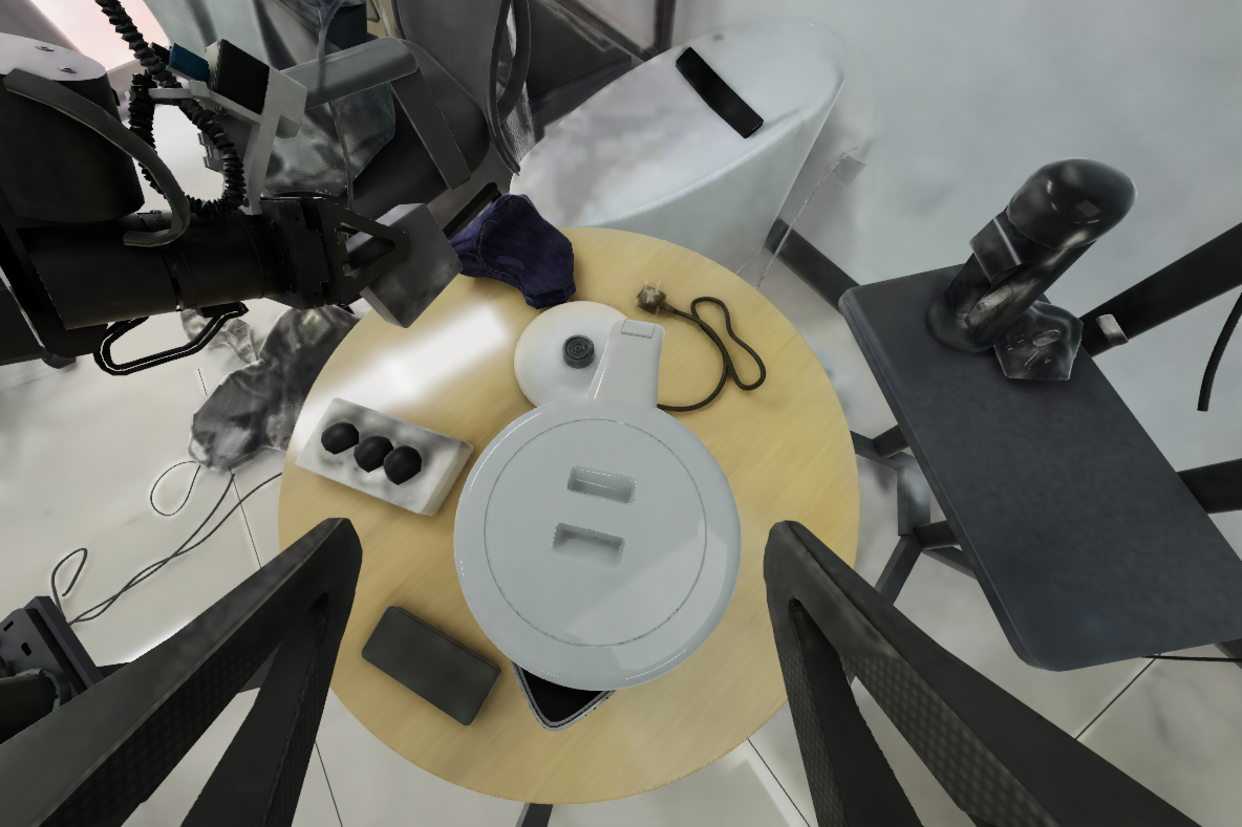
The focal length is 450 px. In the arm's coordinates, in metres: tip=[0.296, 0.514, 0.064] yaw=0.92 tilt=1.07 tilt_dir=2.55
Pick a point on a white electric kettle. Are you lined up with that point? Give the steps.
White electric kettle: pixel (649, 577)
Going straight down, the gripper lands at: (586, 561)
Error right in the image ≈ 0.027 m
Error up in the image ≈ -0.006 m
Image right, in the arm's axes = (cos(yaw), sin(yaw)) = (cos(0.92), sin(0.92)) = (0.606, 0.796)
Image up, in the arm's axes = (-sin(yaw), cos(yaw)) = (-0.796, 0.606)
Move = error right * image right + error up * image up = 0.027 * (0.606, 0.796) + (-0.006) * (-0.796, 0.606) = (0.021, 0.018) m
Target = tip + move = (0.296, 0.514) + (0.021, 0.018) = (0.317, 0.532) m
Distance to move = sqrt(0.021^2 + 0.018^2) = 0.028 m
Lined up (within 0.02 m)? 0.028 >= 0.02, so no
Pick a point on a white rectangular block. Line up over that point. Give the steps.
White rectangular block: pixel (406, 476)
Going straight down, the gripper lands at: (586, 561)
Error right in the image ≈ -0.185 m
Error up in the image ≈ 0.089 m
Image right, in the arm's axes = (cos(yaw), sin(yaw)) = (cos(0.92), sin(0.92)) = (0.606, 0.796)
Image up, in the arm's axes = (-sin(yaw), cos(yaw)) = (-0.796, 0.606)
Move = error right * image right + error up * image up = -0.185 * (0.606, 0.796) + 0.089 * (-0.796, 0.606) = (-0.183, -0.093) m
Target = tip + move = (0.296, 0.514) + (-0.183, -0.093) = (0.113, 0.421) m
Distance to move = sqrt((-0.183)^2 + (-0.093)^2) = 0.205 m
Lined up before moving (within 0.02 m)? 0.205 >= 0.02, so no
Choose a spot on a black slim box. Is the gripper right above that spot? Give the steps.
Black slim box: pixel (425, 650)
Going straight down, the gripper lands at: (586, 561)
Error right in the image ≈ -0.153 m
Error up in the image ≈ -0.061 m
Image right, in the arm's axes = (cos(yaw), sin(yaw)) = (cos(0.92), sin(0.92)) = (0.606, 0.796)
Image up, in the arm's axes = (-sin(yaw), cos(yaw)) = (-0.796, 0.606)
Move = error right * image right + error up * image up = -0.153 * (0.606, 0.796) + (-0.061) * (-0.796, 0.606) = (-0.044, -0.159) m
Target = tip + move = (0.296, 0.514) + (-0.044, -0.159) = (0.252, 0.355) m
Distance to move = sqrt((-0.044)^2 + (-0.159)^2) = 0.165 m
Lined up (within 0.02 m)? 0.165 >= 0.02, so no
